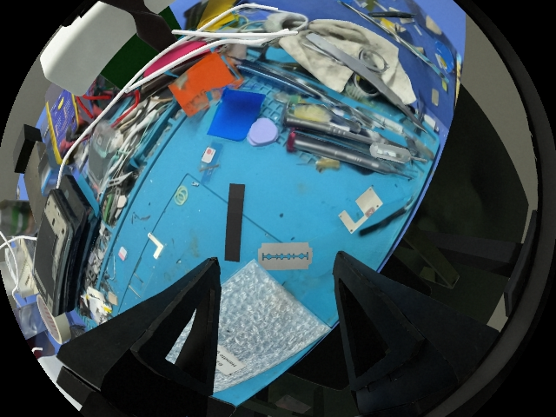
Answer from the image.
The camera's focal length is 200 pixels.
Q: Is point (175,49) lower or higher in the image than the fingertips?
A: Point (175,49) is higher in the image.
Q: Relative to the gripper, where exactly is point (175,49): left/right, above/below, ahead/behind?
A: 8.9 cm left, 13.9 cm up and 10.7 cm forward.
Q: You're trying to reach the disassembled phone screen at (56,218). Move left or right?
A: Hmm, left.
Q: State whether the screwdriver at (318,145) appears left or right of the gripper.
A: Right, I think.
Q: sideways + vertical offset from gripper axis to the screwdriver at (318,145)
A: The gripper should go 3.2 cm right and 4.5 cm up.
